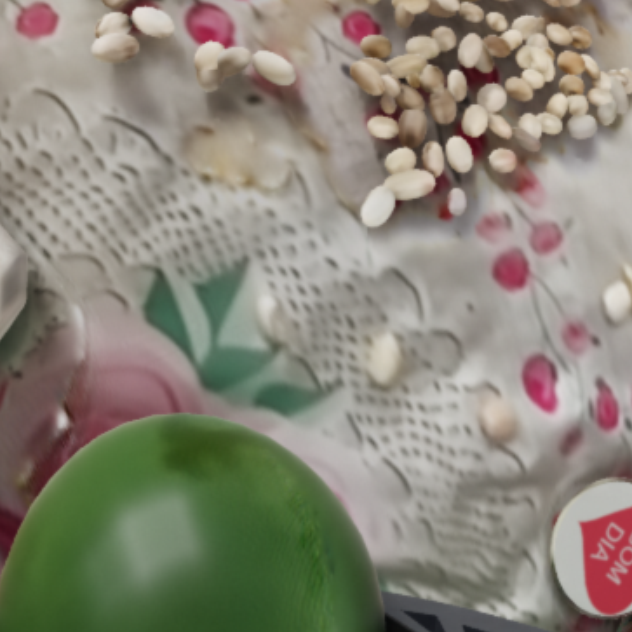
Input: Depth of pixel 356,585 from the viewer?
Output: About 74 millimetres from the camera.
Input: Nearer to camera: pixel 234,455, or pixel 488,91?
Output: Pixel 234,455.
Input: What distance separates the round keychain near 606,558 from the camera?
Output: I'd estimate 149 millimetres.
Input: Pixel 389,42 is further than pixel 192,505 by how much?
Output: By about 67 millimetres.
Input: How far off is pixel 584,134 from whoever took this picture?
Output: I'd say 151 millimetres.
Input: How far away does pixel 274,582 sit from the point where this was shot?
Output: 66 millimetres from the camera.
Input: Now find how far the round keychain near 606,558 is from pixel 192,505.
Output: Around 131 millimetres.
